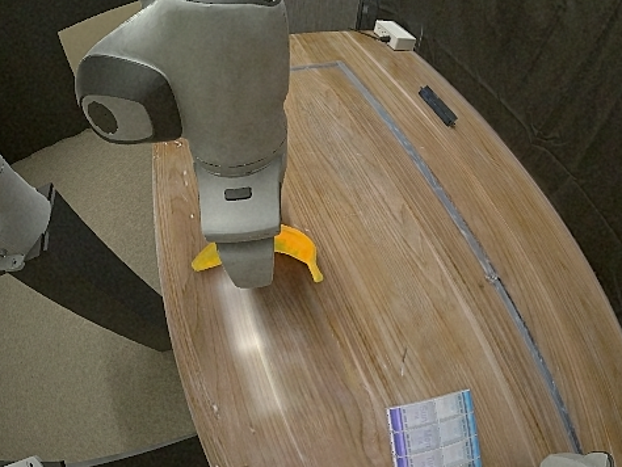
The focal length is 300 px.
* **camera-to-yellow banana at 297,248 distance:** 39.4 centimetres.
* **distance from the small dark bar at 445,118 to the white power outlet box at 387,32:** 39.5 centimetres.
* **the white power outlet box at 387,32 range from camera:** 74.9 centimetres.
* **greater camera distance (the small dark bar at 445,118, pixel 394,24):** Pixel 394,24.
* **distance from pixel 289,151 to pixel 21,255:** 53.5 centimetres.
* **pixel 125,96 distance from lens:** 15.7 centimetres.
